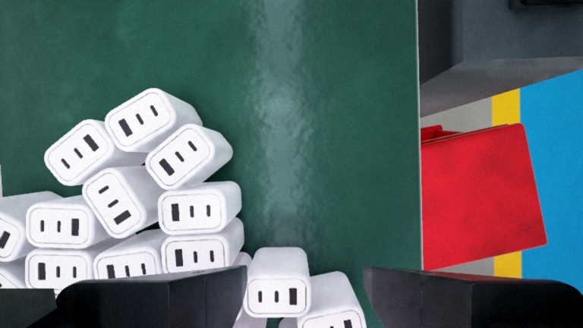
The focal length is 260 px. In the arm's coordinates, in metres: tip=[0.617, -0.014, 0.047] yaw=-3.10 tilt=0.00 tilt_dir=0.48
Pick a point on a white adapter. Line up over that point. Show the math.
White adapter: pixel (54, 227)
Going straight down, the gripper lands at: (300, 227)
Gap right in the image ≈ -0.161 m
Gap up in the image ≈ 0.015 m
Image right, in the arm's axes = (cos(yaw), sin(yaw)) = (cos(-3.10), sin(-3.10)) = (-0.999, -0.042)
Image up, in the arm's axes = (-sin(yaw), cos(yaw)) = (0.042, -0.999)
Move = gap right × image right + gap up × image up = -0.161 × (-0.999, -0.042) + 0.015 × (0.042, -0.999) = (0.161, -0.008) m
Target = tip + move = (0.617, -0.014) + (0.161, -0.008) = (0.778, -0.022) m
Distance to move = √(0.161² + (-0.008)²) = 0.161 m
Already lined up (within 0.02 m)? 0.161 ≥ 0.02, so no
